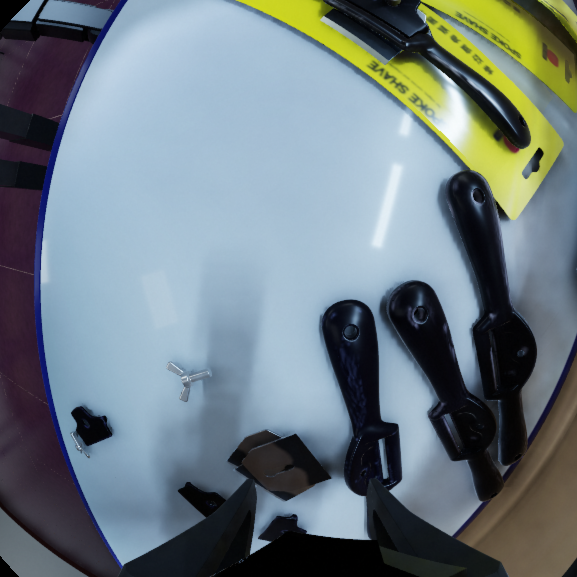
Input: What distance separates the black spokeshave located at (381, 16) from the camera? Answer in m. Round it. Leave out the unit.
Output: 0.09
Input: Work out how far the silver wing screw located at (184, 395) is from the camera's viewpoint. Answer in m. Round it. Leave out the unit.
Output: 0.14
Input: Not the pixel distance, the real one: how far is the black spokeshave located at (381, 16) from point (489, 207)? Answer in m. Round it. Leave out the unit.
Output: 0.11
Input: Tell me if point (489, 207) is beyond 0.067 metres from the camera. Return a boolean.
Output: True
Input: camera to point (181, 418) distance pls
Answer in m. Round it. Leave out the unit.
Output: 0.15
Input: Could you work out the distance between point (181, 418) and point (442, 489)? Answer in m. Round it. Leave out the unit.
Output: 0.19
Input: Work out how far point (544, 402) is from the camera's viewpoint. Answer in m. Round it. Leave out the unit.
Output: 0.13
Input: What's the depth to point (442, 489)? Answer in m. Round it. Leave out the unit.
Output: 0.15
